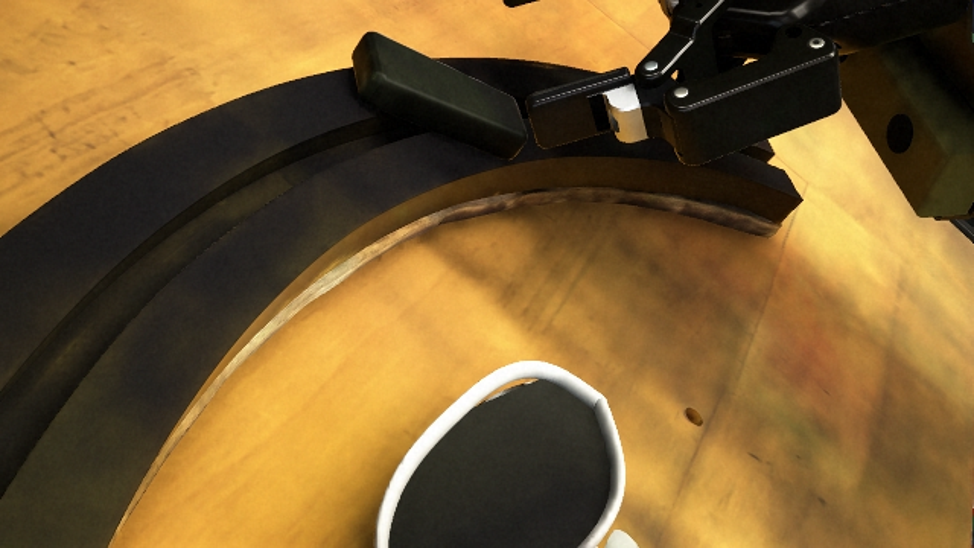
Query: Work out how long the black rounded block at pixel (496, 114) is. Answer in a sentence.
Result: Lengthwise, the black rounded block at pixel (496, 114) comes in at around 7.5cm.
Query: In this picture, how far from the camera is the black rounded block at pixel (496, 114)? Answer in a sentence.
Result: The distance from the camera to the black rounded block at pixel (496, 114) comes out to 44.9cm.
